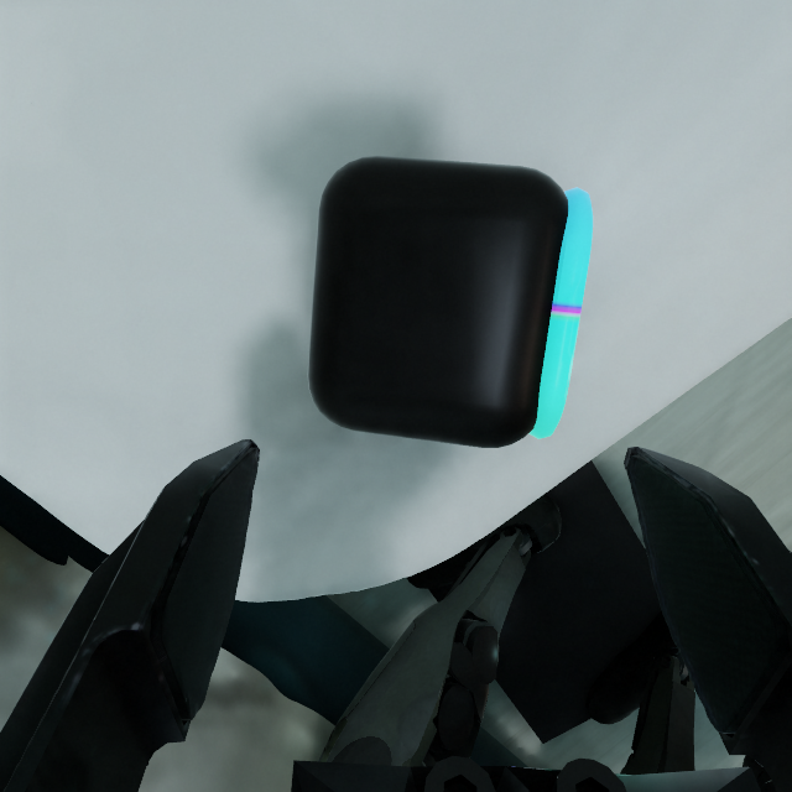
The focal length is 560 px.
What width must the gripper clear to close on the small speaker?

70 mm

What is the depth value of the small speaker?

142 mm

